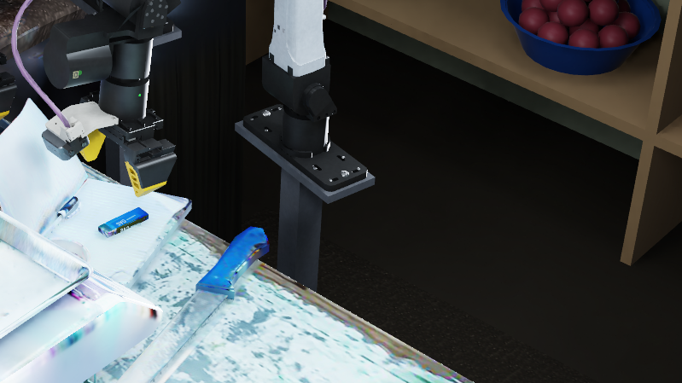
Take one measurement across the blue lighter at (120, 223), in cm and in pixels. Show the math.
Real size: about 6.6 cm
Edges: (100, 233), (145, 212)
Apparent size = sqrt((145 - 100)^2 + (233 - 212)^2) = 50 px
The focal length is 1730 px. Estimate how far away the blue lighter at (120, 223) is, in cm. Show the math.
Distance = focal length * real size / apparent size = 1730 * 6.6 / 50 = 228.4 cm
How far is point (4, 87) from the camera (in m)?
2.260
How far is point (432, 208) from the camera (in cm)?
363.1
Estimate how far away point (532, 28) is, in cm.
349.7
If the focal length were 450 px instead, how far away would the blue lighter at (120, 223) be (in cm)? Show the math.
Distance = focal length * real size / apparent size = 450 * 6.6 / 50 = 59.4 cm
